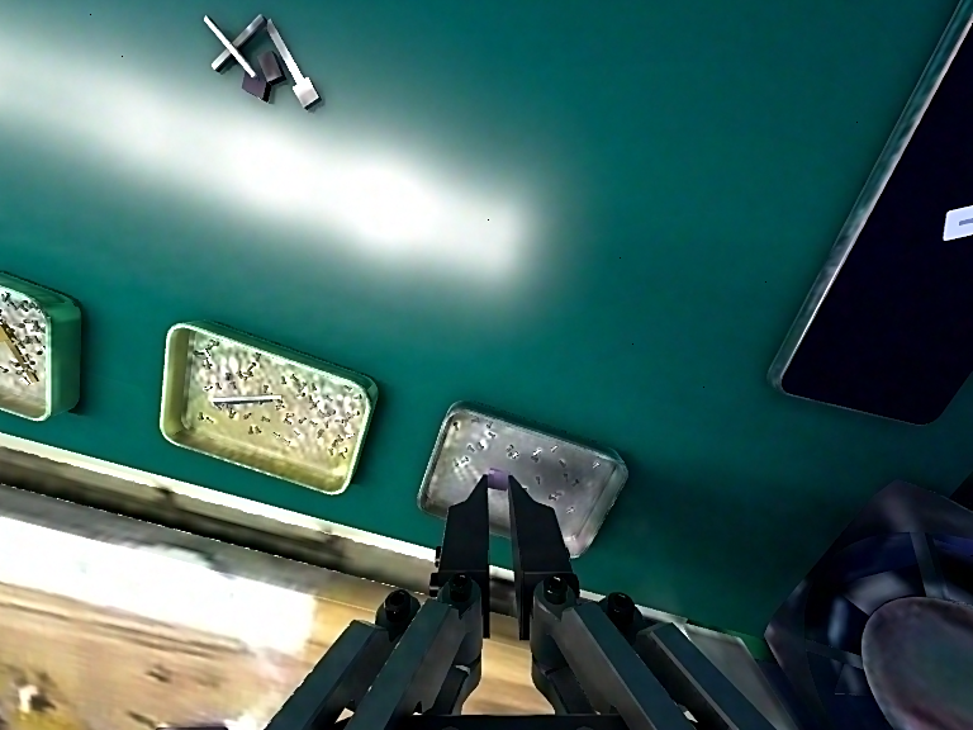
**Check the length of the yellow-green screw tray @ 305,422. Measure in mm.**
Best guess, 92 millimeters.

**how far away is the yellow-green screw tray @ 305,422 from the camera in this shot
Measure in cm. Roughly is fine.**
Around 17 centimeters.

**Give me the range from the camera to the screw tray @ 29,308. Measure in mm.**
I'd estimate 153 millimeters.

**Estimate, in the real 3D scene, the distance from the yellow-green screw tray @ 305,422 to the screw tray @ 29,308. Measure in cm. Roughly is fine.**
~13 centimeters

